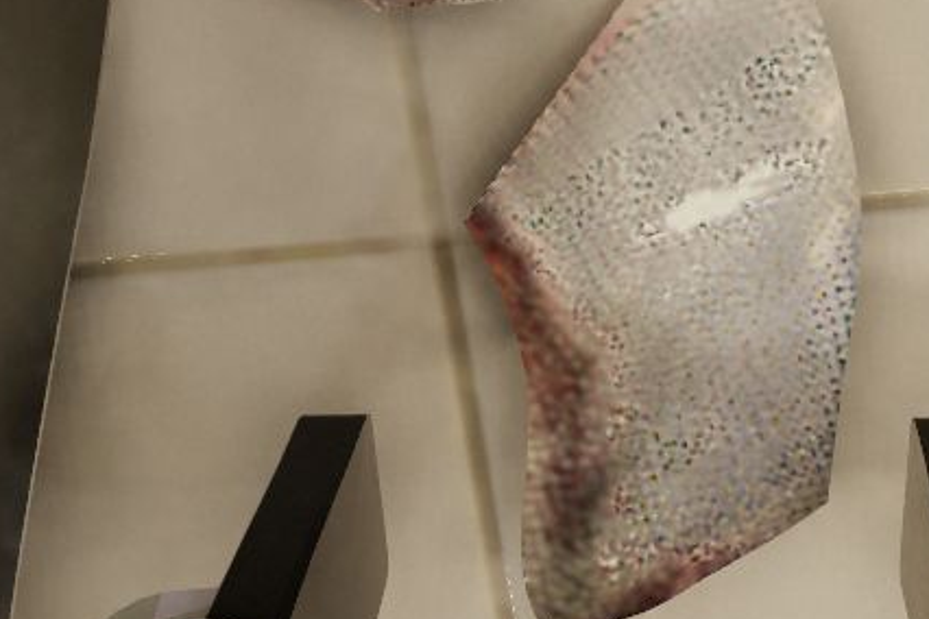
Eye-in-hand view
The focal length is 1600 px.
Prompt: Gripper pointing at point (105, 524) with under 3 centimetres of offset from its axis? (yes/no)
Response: No.

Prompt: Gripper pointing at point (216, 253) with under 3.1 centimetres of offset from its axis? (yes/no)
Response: No.

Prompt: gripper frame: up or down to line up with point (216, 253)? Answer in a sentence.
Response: Move the gripper up.

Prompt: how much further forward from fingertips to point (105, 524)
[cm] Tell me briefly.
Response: Roughly 1.6 centimetres ahead of the tips.

